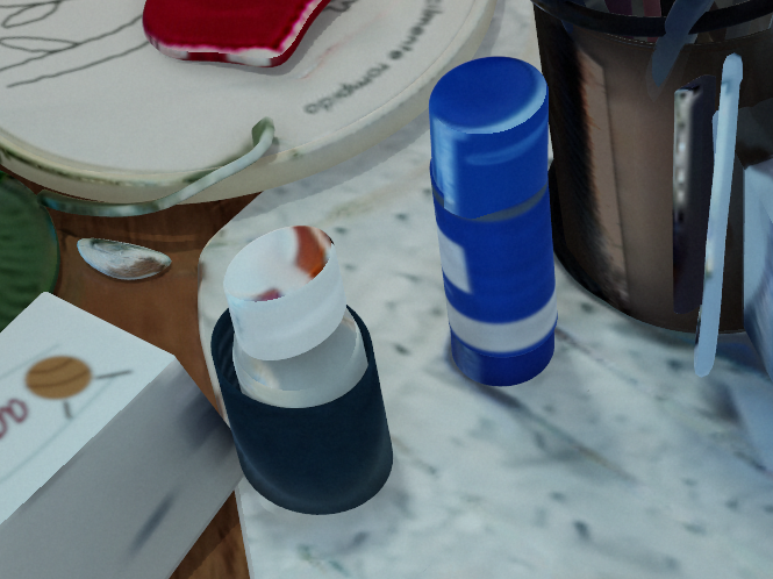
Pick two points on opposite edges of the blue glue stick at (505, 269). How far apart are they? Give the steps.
Physical size ≈ 2.6 cm
Opposite edges: (442, 274), (554, 266)
Size in pixels = √((554 - 442)² + (274 - 266)²) = 112 px
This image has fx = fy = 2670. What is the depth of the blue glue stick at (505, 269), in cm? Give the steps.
Depth = focal length · physical size / size in pixels = 2670 · 2.6 / 112 = 62.0 cm
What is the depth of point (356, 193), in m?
0.696
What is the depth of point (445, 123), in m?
0.574
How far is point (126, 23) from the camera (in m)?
0.736
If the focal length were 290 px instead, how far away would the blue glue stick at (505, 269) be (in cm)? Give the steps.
Depth = focal length · physical size / size in pixels = 290 · 2.6 / 112 = 6.7 cm
